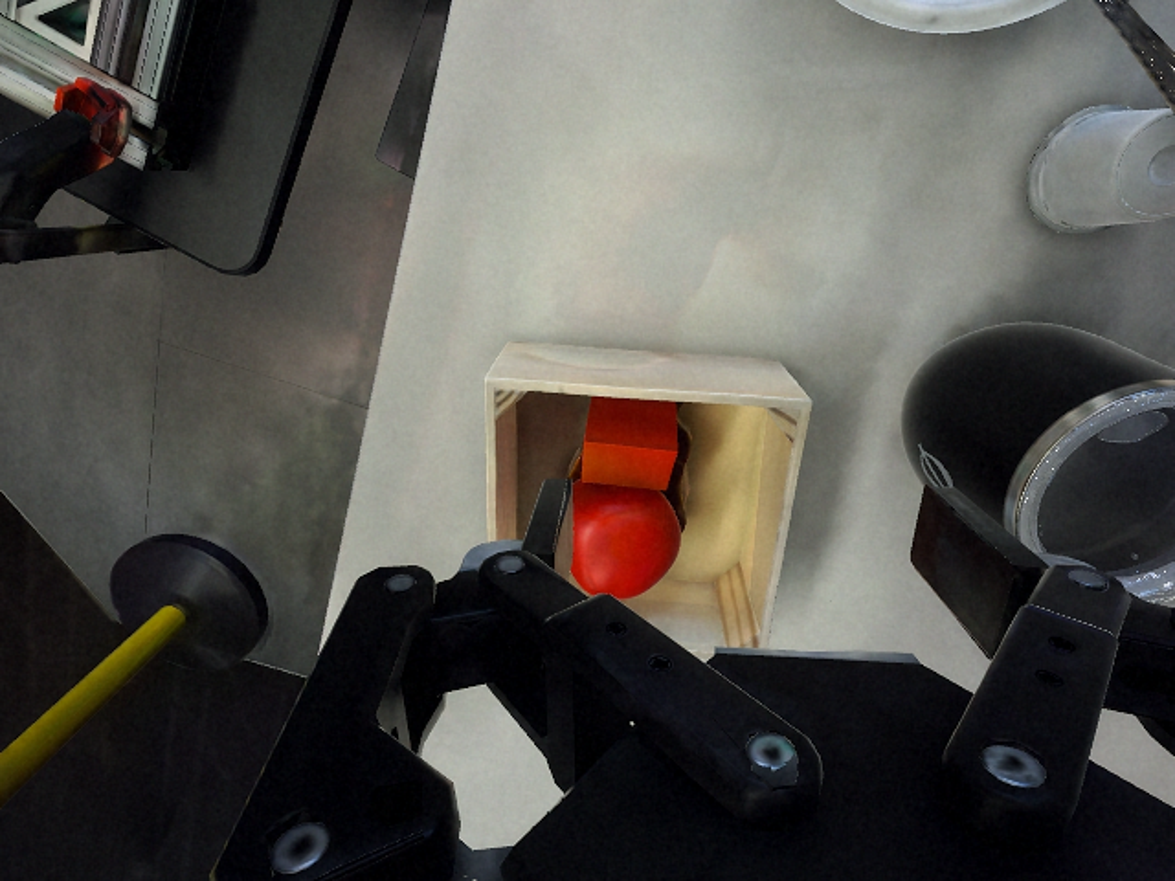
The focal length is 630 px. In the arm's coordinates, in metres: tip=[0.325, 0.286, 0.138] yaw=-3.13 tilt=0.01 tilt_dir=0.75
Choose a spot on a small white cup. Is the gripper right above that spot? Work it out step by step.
Small white cup: pixel (1111, 169)
Going straight down, the gripper lands at: (697, 396)
Error right in the picture ≈ 0.146 m
Error up in the picture ≈ 0.084 m
Picture right, in the arm's axes = (cos(yaw), sin(yaw)) = (cos(-3.13), sin(-3.13)) = (-1.000, -0.012)
Picture up, in the arm's axes = (-sin(yaw), cos(yaw)) = (0.012, -1.000)
Move = error right · picture right + error up · picture up = 0.146 · (-1.000, -0.012) + 0.084 · (0.012, -1.000) = (-0.145, -0.086) m
New position = tip + move = (0.325, 0.286) + (-0.145, -0.086) = (0.180, 0.200) m
Distance to move = √((-0.145)² + (-0.086)²) = 0.169 m
Lined up (within 0.02 m)? 0.169 ≥ 0.02, so no
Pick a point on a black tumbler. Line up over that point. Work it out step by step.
Black tumbler: pixel (984, 424)
Going straight down, the gripper lands at: (697, 396)
Error right in the picture ≈ 0.101 m
Error up in the picture ≈ -0.002 m
Picture right, in the arm's axes = (cos(yaw), sin(yaw)) = (cos(-3.13), sin(-3.13)) = (-1.000, -0.012)
Picture up, in the arm's axes = (-sin(yaw), cos(yaw)) = (0.012, -1.000)
Move = error right · picture right + error up · picture up = 0.101 · (-1.000, -0.012) + (-0.002) · (0.012, -1.000) = (-0.101, 0.001) m
New position = tip + move = (0.325, 0.286) + (-0.101, 0.001) = (0.224, 0.287) m
Distance to move = √((-0.101)² + 0.001²) = 0.101 m
Lined up already (within 0.02 m)? 0.101 ≥ 0.02, so no
